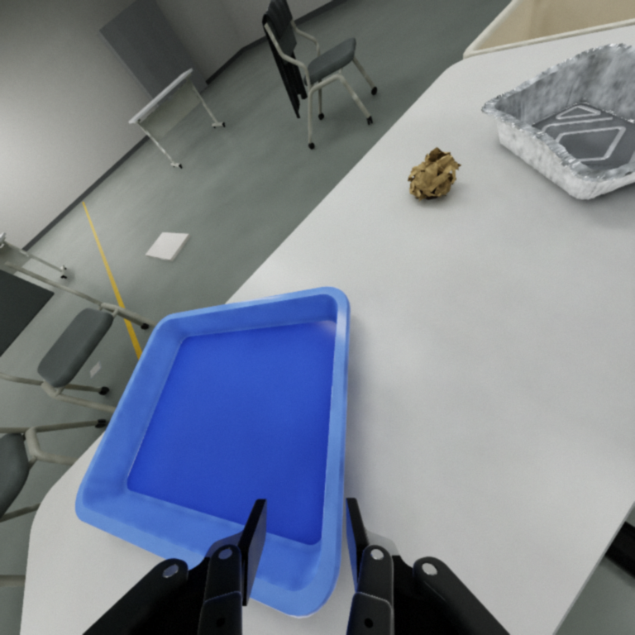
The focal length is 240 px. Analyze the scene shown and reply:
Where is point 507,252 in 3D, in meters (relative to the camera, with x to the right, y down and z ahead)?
(0.221, -0.076, 0.275)

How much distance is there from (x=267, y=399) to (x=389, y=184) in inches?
16.08

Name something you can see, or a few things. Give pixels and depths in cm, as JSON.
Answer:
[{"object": "chair", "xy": [16, 459], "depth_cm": 104.0}, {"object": "silver foil tray", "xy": [597, 126], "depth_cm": 30.4}, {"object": "blue tray", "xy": [233, 424], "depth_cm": 31.2}, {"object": "brown crumpled paper ball", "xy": [434, 183], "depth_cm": 33.0}]

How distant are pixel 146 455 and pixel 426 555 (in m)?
0.375

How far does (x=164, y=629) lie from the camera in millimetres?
81

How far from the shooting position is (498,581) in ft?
0.547

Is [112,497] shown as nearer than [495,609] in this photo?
No

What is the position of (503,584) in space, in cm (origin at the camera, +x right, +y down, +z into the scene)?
(13.0, 18.7, 16.6)

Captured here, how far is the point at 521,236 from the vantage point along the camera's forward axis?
278 mm

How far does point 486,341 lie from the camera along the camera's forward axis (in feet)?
0.790

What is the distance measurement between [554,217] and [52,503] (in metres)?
0.828

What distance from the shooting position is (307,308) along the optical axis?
1.066 ft

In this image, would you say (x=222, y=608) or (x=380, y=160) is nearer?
(x=222, y=608)

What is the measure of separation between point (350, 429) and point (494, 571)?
0.139 metres

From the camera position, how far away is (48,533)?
1.176ft

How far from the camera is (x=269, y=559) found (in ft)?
0.673

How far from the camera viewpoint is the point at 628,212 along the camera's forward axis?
0.799ft

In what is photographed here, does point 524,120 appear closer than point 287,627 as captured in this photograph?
No
